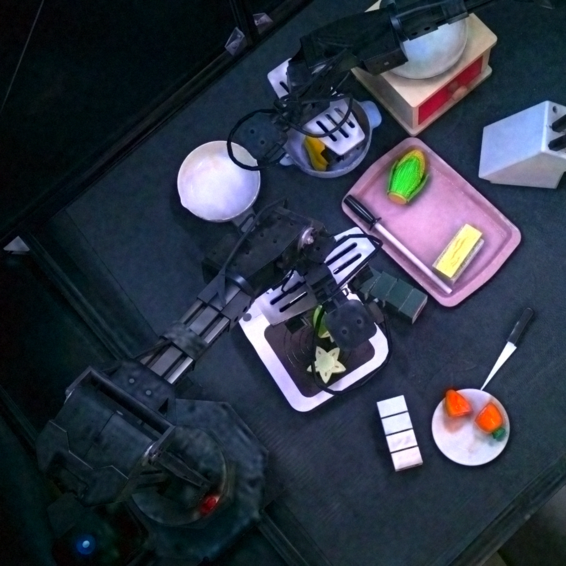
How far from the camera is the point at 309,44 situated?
124.5 centimetres

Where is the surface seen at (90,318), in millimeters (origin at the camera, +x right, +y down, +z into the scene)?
(-267, 49, 1473)

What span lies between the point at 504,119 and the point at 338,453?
19.56 inches

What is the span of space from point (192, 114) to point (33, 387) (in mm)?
450

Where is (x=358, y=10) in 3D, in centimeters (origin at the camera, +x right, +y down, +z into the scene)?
(11.0, -39.8, 155.6)

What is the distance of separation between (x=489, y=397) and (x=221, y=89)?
0.58m

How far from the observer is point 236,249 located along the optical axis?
108.7 centimetres

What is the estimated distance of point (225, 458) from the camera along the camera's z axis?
1.32 metres

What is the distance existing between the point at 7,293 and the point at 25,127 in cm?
27.8

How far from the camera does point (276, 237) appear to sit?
43.60 inches

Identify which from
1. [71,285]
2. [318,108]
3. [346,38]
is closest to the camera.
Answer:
[346,38]

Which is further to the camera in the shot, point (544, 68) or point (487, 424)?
point (544, 68)

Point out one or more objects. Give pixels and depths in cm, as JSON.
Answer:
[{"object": "green star-shaped toy", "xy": [327, 365], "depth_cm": 136.7}, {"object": "toy paring knife", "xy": [512, 341], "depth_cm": 140.1}, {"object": "white knife holder", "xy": [519, 140], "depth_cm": 138.1}]

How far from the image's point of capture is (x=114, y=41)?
133.2cm

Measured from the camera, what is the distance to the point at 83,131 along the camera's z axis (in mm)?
1449

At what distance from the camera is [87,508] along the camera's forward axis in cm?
139.5

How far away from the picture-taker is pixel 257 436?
142.1 centimetres

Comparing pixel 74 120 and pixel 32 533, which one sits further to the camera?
pixel 74 120
